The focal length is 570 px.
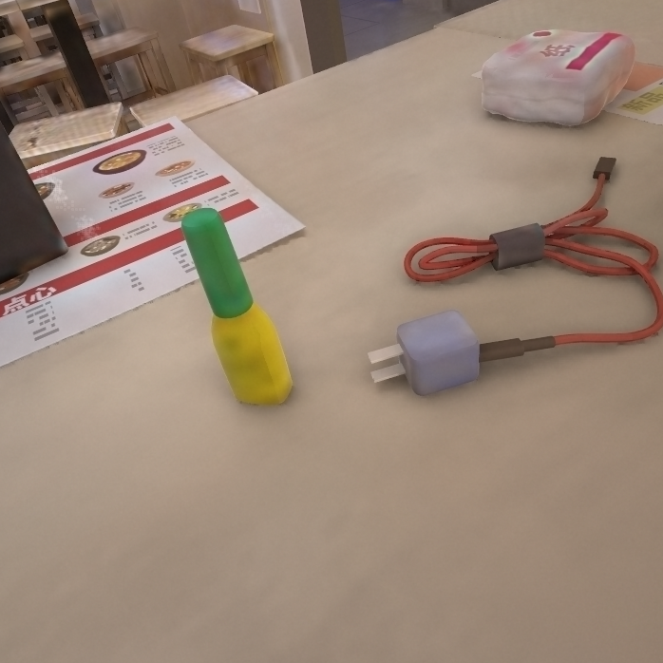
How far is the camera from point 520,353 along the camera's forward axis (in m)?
0.262

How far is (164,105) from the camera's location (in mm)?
1618

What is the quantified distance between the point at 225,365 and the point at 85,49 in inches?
79.47

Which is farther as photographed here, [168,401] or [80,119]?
[80,119]

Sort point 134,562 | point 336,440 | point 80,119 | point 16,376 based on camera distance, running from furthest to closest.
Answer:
point 80,119 > point 16,376 > point 336,440 > point 134,562

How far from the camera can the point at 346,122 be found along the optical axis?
0.528 meters

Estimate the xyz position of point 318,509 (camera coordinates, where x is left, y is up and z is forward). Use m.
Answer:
(0.005, -0.072, 0.230)

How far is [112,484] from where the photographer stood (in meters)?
0.257

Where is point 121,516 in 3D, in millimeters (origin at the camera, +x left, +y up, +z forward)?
(89, -78, 244)

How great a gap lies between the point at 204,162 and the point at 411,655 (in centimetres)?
43.2

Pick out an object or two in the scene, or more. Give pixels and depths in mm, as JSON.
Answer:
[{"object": "stool", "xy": [231, 47], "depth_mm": 1990}, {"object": "grey charger", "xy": [426, 363], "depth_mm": 251}]

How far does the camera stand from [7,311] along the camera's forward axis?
0.378 m

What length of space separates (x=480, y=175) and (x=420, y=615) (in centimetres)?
31.4

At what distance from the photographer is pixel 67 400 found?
0.305 metres

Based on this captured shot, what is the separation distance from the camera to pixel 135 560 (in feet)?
0.744

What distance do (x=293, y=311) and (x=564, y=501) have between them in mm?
176

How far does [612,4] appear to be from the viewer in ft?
2.173

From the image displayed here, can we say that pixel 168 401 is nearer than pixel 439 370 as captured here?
No
